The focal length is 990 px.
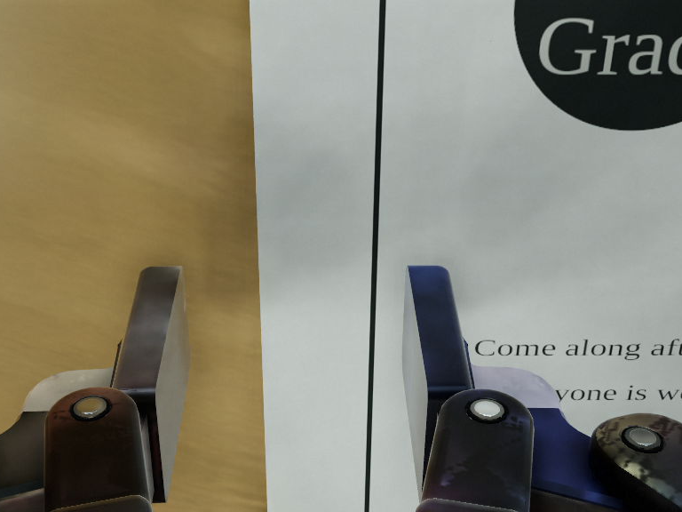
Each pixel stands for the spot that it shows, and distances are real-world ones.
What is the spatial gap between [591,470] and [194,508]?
114 millimetres

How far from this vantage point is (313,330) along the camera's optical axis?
19.0 centimetres

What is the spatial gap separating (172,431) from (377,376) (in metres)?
0.054

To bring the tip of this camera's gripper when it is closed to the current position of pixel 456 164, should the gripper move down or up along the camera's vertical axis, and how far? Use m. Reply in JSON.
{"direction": "up", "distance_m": 0.026}

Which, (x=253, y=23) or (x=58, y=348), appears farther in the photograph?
(x=58, y=348)

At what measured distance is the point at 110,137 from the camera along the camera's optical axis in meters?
0.171

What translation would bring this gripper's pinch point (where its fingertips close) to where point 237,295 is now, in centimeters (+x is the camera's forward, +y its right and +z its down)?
(1.4, -1.2, -0.3)

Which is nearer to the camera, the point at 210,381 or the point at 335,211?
the point at 335,211

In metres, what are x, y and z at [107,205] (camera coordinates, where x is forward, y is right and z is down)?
(0.177, -0.042, -0.009)

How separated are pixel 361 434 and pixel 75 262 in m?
0.067

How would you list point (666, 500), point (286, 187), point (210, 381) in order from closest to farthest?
1. point (666, 500)
2. point (286, 187)
3. point (210, 381)

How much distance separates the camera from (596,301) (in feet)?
0.618

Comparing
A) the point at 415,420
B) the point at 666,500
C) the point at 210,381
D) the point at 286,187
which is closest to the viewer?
the point at 666,500

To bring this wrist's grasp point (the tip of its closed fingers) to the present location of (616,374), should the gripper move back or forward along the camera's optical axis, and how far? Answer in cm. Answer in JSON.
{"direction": "forward", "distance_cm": 2.3}

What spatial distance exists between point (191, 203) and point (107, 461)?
69mm

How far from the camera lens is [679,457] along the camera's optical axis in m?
0.120

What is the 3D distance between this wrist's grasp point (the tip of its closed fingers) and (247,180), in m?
0.025

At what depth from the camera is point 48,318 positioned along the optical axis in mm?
189

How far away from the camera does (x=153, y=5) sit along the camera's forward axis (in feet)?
0.524

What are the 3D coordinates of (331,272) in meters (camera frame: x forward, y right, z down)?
(0.183, -0.002, 0.003)

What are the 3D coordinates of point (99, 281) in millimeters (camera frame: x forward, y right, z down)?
(185, -46, 5)

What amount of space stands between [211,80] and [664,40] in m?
0.075

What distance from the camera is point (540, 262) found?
0.184 m

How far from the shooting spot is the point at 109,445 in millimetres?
121

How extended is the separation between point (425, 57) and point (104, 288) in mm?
74

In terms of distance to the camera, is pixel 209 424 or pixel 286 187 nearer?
pixel 286 187

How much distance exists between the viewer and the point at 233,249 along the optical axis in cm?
18.3
